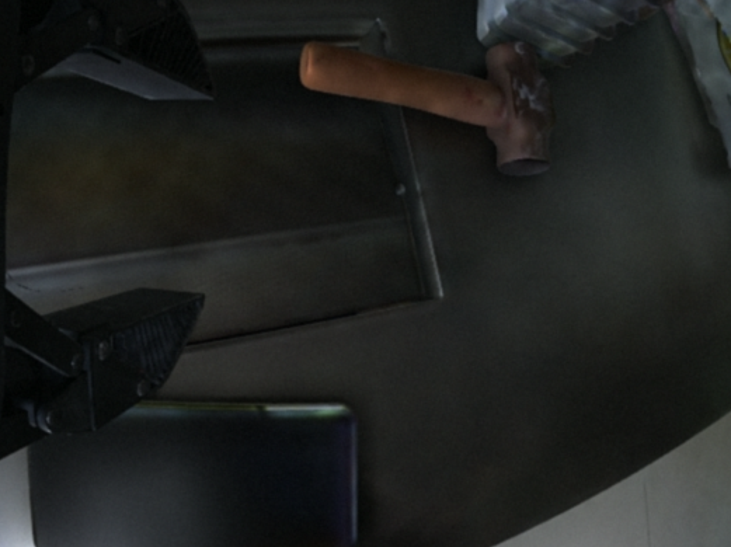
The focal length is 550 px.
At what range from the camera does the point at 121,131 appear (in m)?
0.273

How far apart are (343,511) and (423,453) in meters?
0.055

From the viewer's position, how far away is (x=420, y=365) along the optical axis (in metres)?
0.291

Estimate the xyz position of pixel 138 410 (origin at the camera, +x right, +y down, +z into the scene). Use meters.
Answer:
(-0.101, 0.062, 0.229)

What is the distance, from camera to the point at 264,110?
0.998 ft

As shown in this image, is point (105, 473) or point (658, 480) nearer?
point (105, 473)

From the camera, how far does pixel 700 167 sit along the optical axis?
15.99 inches

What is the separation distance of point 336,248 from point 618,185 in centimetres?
21.2

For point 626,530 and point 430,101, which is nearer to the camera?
point 430,101

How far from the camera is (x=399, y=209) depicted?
314 mm

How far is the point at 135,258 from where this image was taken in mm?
260

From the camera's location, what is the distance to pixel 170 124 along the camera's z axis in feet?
0.930

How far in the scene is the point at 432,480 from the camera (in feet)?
0.937

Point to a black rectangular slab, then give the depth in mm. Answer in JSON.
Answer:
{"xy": [142, 497], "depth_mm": 223}

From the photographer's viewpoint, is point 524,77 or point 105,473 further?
point 524,77

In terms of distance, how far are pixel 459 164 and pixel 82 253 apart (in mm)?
214

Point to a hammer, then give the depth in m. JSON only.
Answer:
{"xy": [504, 110], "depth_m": 0.303}

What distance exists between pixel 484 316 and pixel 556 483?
0.118 meters

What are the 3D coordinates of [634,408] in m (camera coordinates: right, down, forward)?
(0.184, 0.096, 0.343)
